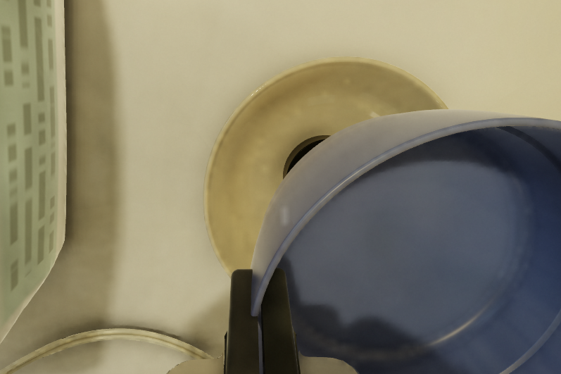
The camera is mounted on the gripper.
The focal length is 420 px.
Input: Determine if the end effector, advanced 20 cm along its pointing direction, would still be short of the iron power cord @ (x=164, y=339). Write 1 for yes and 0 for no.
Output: 0
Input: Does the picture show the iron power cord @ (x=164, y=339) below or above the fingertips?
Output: The iron power cord @ (x=164, y=339) appears below the fingertips in the picture.
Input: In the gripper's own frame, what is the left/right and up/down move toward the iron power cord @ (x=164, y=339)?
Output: Shift 5.9 cm to the left and 14.2 cm down.
